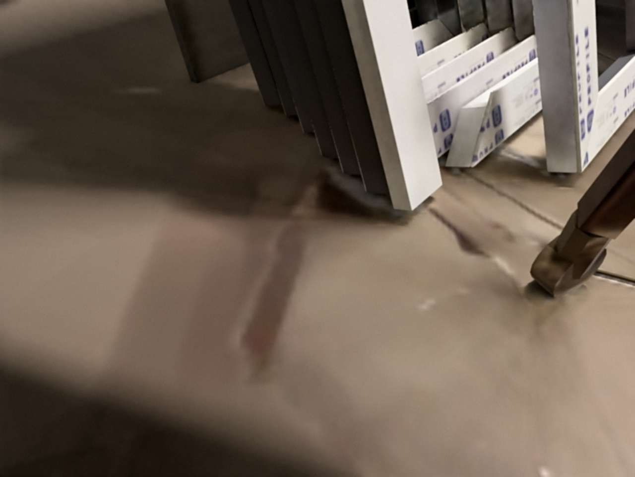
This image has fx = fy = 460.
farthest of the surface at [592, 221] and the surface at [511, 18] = surface at [511, 18]
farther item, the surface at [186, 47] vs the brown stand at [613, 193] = surface at [186, 47]
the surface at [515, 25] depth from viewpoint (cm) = 83.2
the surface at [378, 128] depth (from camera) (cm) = 52.5
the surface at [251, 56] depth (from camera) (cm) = 73.4
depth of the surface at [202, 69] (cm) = 84.5
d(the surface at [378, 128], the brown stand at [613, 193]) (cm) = 24.4
